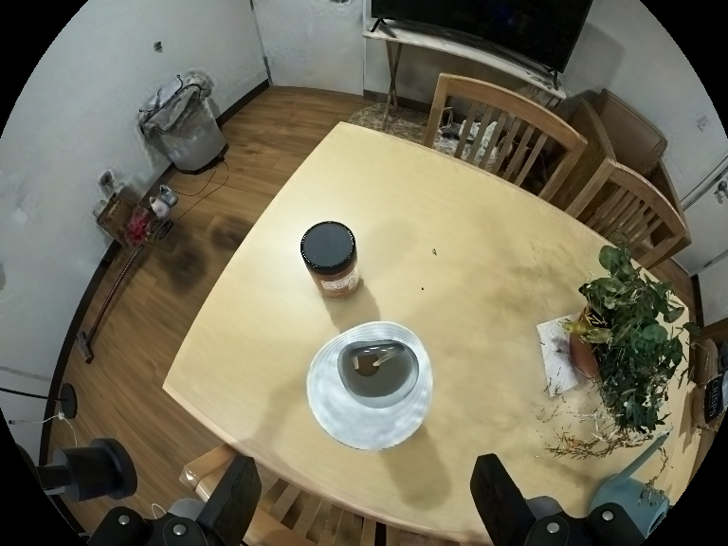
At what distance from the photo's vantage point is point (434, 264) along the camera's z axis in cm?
47.1

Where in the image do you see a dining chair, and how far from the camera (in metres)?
(578, 146), 0.521 metres

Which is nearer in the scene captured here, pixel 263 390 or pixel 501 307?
pixel 263 390

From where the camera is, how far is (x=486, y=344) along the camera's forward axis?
16.31 inches

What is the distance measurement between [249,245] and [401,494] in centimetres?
52.5

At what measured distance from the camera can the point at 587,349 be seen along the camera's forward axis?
32.2cm

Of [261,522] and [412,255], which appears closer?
[261,522]

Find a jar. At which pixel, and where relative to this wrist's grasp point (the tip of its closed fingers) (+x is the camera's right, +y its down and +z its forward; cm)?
[338, 283], offset (-3.7, -6.3, 28.7)

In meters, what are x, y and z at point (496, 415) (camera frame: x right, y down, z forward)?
(0.222, 0.239, 0.366)

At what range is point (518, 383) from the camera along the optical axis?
15.16 inches

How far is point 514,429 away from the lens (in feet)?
1.16

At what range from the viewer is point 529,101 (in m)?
0.54

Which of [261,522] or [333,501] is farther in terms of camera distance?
[333,501]

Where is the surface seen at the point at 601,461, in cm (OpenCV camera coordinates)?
(50.2, 39.8, 30.0)

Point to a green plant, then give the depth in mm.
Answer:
(627, 319), 265 mm

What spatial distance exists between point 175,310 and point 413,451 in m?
1.38

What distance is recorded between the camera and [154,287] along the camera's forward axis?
123.3 centimetres

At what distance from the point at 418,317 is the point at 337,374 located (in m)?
0.32

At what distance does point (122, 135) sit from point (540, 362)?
2180mm

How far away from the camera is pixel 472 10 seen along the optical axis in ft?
2.54

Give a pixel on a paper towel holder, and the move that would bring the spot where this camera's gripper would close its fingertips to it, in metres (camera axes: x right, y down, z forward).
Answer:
(394, 348), offset (0.016, -0.037, 0.051)
